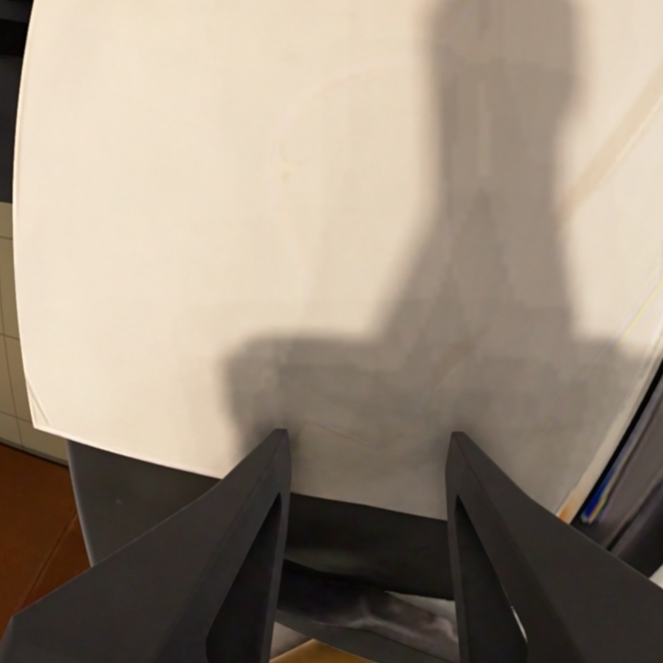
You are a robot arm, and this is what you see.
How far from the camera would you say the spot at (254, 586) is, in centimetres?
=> 8.9 cm
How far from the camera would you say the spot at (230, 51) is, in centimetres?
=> 8.0 cm
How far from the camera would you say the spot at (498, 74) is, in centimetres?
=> 7.9 cm
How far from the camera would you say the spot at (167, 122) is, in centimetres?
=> 8.6 cm
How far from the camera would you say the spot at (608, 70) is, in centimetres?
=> 7.5 cm
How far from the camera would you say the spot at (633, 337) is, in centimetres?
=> 9.9 cm
